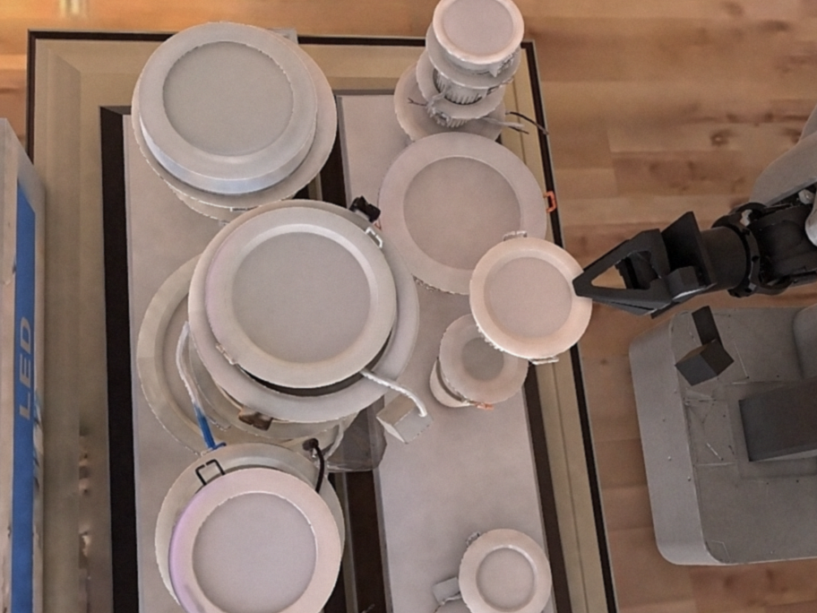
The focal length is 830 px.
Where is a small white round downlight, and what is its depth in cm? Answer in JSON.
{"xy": [517, 578], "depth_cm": 81.8}
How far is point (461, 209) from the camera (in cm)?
83.8
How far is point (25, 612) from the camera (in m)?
0.79
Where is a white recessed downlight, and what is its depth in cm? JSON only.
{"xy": [537, 289], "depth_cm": 71.3}
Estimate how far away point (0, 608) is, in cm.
71.1
